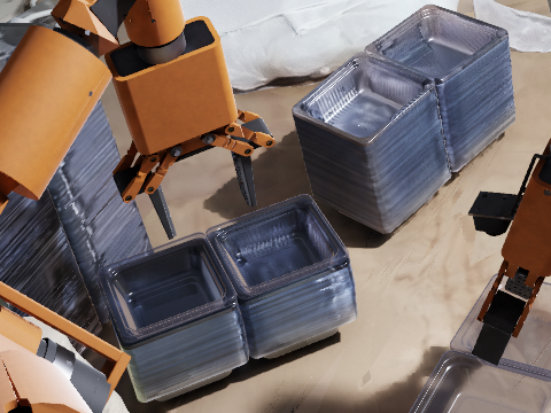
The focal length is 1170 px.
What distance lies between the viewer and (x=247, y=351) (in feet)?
3.355

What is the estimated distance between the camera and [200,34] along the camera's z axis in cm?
86.7

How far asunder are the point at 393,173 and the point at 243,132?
22.2cm

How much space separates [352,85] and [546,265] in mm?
406

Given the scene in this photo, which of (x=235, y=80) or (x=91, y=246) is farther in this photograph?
(x=235, y=80)

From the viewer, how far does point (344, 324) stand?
3.411ft

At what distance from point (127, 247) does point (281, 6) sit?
1.368 feet

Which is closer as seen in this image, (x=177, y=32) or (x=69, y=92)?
(x=69, y=92)

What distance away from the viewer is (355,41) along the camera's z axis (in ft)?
4.430

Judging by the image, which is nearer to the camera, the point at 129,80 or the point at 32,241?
the point at 129,80

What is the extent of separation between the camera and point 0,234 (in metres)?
0.998

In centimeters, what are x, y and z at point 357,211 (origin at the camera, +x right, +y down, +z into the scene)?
(8.0, 0.5, 114.6)

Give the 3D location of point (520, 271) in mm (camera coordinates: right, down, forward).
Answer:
(179, 47, 859)

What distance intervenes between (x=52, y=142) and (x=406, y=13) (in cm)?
72.9

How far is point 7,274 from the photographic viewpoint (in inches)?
39.79

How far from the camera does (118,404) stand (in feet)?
3.242

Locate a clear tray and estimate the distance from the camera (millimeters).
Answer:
(140,285), 1057 millimeters

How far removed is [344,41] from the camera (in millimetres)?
1354
